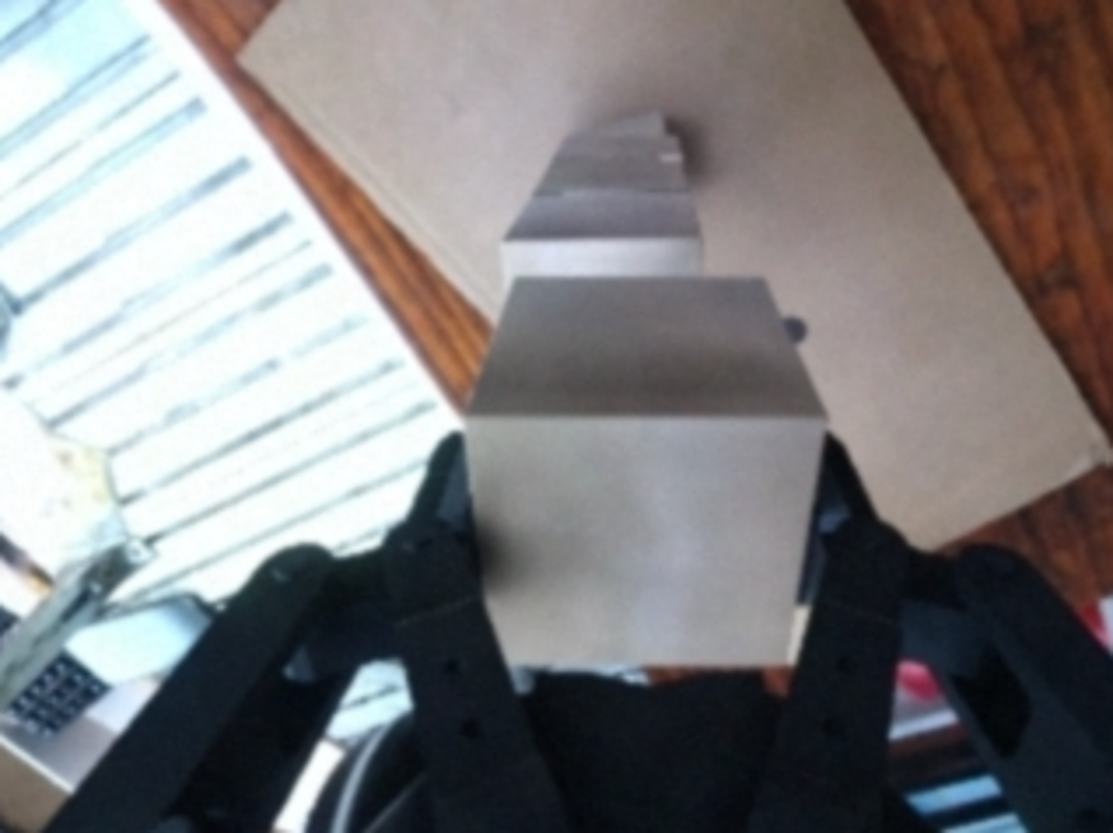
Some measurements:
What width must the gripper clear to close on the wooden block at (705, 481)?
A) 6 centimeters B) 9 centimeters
A

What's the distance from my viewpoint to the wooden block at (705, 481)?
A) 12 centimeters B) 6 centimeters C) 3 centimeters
A

